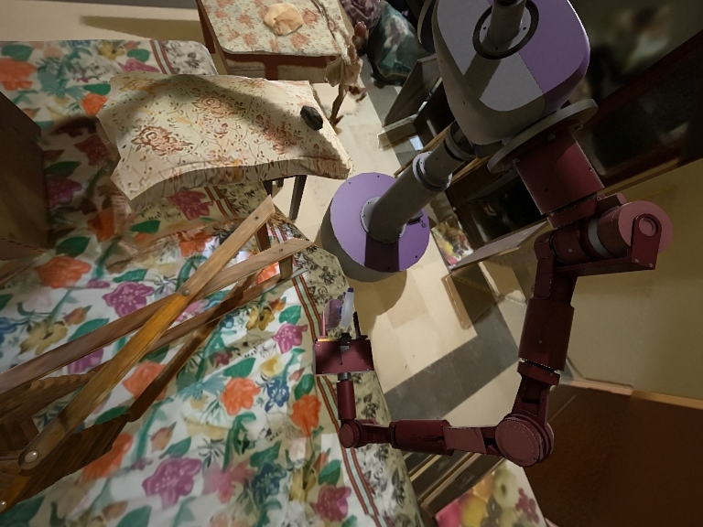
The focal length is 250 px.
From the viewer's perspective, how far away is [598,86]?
1187 mm

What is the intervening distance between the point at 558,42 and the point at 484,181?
1.351 m

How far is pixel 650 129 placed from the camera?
3.370ft

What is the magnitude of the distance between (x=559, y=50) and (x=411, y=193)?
56.3 centimetres

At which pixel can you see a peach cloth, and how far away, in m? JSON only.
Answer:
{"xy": [277, 16], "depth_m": 1.163}

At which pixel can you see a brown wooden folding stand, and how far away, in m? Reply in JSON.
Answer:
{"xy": [19, 478], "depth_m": 0.401}

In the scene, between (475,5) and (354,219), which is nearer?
(475,5)

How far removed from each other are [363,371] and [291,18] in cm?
157.7

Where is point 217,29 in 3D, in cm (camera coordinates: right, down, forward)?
(-59.5, -103.8, 109.7)

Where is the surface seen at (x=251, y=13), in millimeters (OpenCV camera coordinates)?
(-472, -1178, 1164)

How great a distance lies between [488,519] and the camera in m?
0.864

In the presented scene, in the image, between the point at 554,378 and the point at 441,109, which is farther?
the point at 441,109

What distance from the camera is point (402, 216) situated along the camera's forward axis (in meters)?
1.056

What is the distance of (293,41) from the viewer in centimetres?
119.5

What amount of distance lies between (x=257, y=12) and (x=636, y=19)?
5.424 feet

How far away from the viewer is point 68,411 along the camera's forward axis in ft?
1.405

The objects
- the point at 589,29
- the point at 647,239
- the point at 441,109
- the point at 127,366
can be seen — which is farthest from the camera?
the point at 441,109

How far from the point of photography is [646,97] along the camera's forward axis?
1.011 meters

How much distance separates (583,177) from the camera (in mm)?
415
